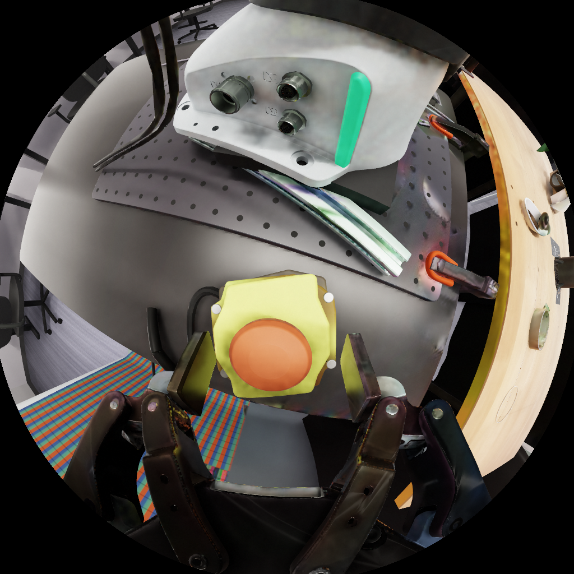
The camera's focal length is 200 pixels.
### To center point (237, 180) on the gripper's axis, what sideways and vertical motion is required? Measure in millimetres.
left: 40; up: 79

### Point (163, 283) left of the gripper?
Yes

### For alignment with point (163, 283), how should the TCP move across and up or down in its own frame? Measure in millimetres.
left: 121; down: 11

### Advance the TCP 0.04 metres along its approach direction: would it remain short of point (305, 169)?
Yes

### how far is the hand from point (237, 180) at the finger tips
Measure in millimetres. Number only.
149

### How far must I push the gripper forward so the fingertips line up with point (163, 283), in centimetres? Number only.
8.4

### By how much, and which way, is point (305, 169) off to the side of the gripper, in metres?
right: 0.019

